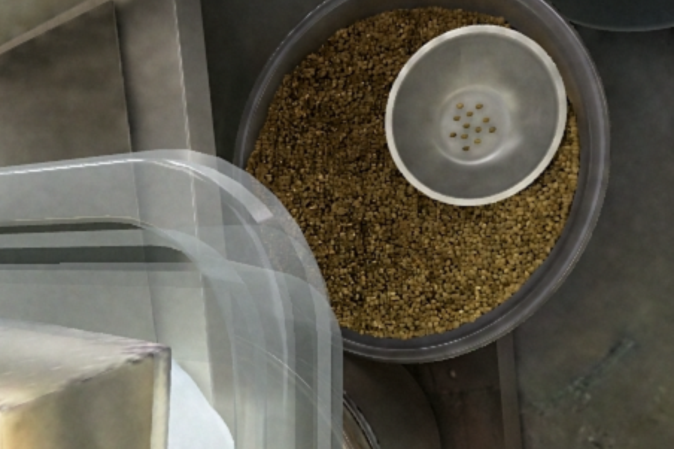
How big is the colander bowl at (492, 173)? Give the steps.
Actual span ≈ 24.9 cm
Opposite edges: (384, 114), (566, 114)
Span in pixels = 566 - 384 = 182 px
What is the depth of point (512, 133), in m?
0.952
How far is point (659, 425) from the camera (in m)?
1.064
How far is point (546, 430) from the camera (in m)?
1.154
